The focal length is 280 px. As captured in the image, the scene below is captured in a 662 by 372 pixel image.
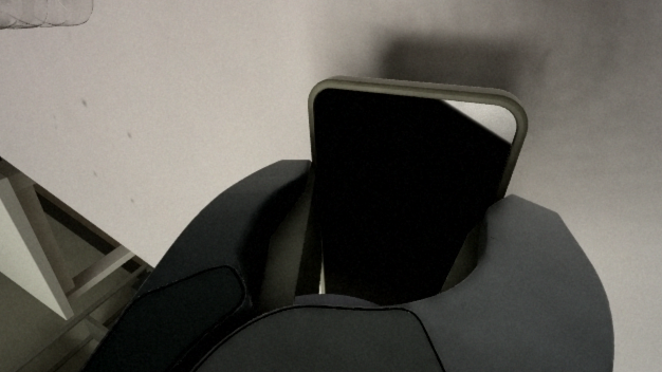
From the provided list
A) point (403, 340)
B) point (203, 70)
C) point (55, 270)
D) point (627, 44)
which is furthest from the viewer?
point (55, 270)

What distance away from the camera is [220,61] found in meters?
0.198

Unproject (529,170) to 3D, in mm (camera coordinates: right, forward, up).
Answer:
(111, 149, 9)

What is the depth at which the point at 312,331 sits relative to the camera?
0.164 ft

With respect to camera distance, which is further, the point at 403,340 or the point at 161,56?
the point at 161,56

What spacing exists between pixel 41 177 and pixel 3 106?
116mm

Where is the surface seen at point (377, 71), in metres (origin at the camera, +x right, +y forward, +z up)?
(0.027, 0.156, 0.066)

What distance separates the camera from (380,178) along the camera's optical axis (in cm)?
11.2

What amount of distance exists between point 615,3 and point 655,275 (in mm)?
150

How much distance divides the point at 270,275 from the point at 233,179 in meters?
0.201

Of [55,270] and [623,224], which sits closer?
[623,224]

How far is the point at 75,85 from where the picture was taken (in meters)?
0.286

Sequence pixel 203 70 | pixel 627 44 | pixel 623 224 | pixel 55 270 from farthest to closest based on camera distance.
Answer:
1. pixel 55 270
2. pixel 203 70
3. pixel 623 224
4. pixel 627 44

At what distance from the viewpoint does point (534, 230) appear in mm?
76

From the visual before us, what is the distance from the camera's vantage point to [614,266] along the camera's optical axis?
0.516 feet

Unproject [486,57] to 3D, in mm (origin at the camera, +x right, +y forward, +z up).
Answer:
(77, 130, 63)

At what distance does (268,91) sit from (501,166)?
0.515 ft

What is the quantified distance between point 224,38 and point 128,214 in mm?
315

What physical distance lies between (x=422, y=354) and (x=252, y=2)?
0.193 metres

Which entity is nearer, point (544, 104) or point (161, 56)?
point (544, 104)

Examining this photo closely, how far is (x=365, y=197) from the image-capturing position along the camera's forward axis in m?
0.121

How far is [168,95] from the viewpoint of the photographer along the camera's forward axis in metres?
0.239

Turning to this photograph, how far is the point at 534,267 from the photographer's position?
61mm
